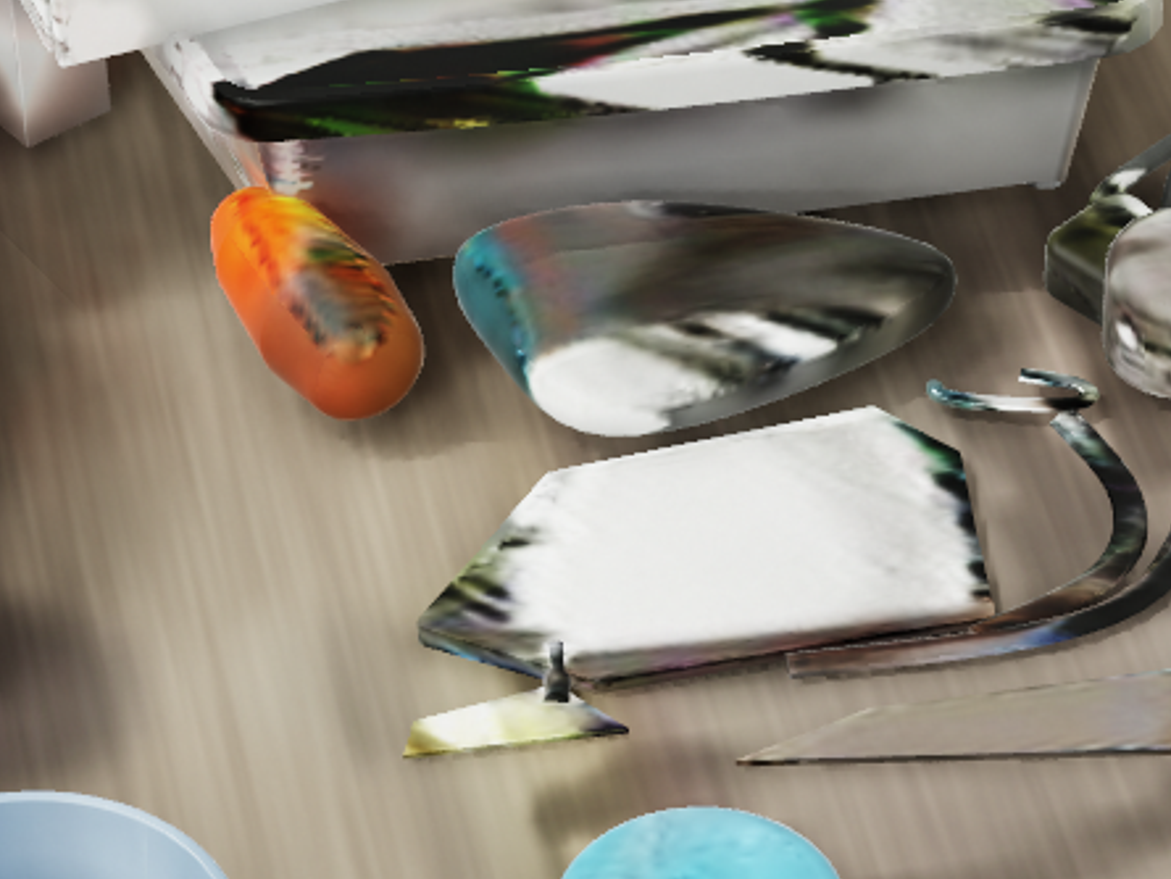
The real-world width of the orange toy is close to four centimetres.
